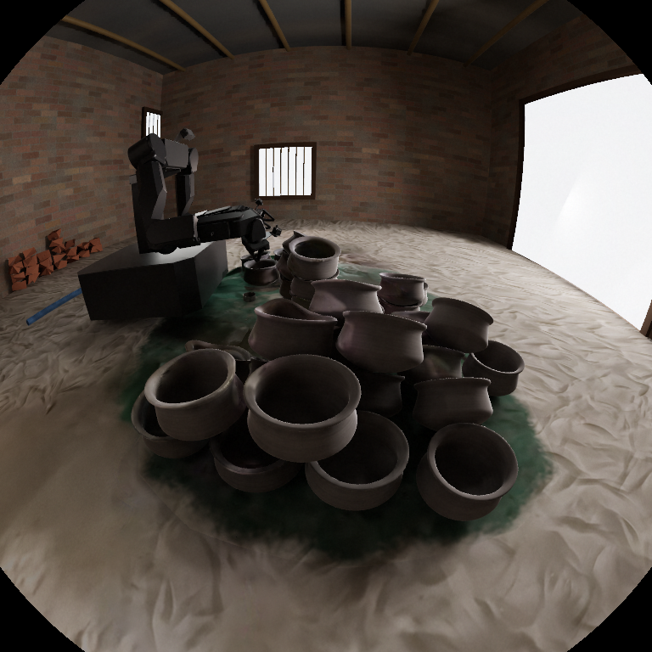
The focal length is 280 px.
Which is farther away in this picture, the spot at pixel x=272, y=220 or the tilted grey pot at x=199, y=376? Answer in a sentence.

I'd go with the spot at pixel x=272, y=220.

If I'm looking through this camera, how far away is the spot at pixel x=164, y=161? Measure in metres. Tell me briefly.

Maybe 0.769 m.

In this image, is the spot at pixel x=185, y=369 over 0.82 m away from the camera? Reply YES or NO.

NO

Between the spot at pixel x=443, y=510 and the spot at pixel x=434, y=404, which is further from where the shot was taken? Tell me briefly.

The spot at pixel x=434, y=404, I'd say.

Compute the norm of the vector from the tilted grey pot at x=199, y=376 to the spot at pixel x=321, y=522. Measure in metres. Tell me briefly.

0.371 m or so.

From where this photo was taken, how far away is the spot at pixel x=248, y=288? Measure in metres. Tell me briefly.

Somewhere near 1.368 m.

Tell me the distance between the spot at pixel x=443, y=510 and the spot at pixel x=248, y=288. Measure in metres. Answer in a sentence.

It comes to 1.265 m.

What's the camera depth reading for the spot at pixel x=321, y=522? Measure in metres. Tell me briefly.

About 0.401 m.

